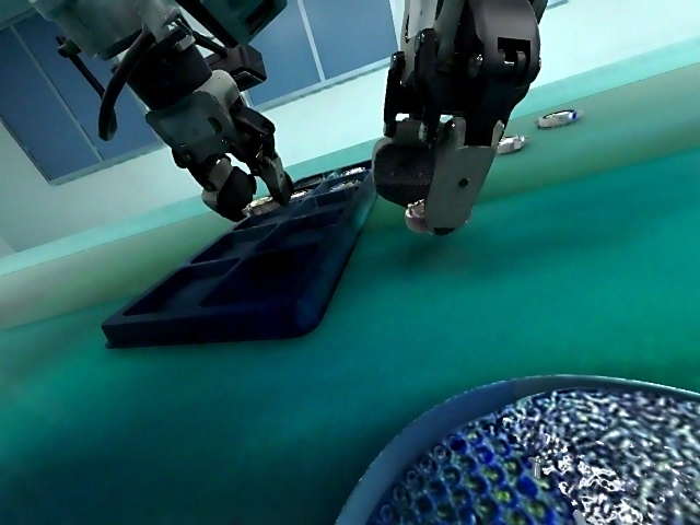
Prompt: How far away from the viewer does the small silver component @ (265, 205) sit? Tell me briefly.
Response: Roughly 294mm from the viewpoint.

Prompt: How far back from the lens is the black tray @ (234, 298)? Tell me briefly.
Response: Roughly 199mm.

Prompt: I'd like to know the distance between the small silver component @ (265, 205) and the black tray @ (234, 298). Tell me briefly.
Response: The distance is about 125mm.

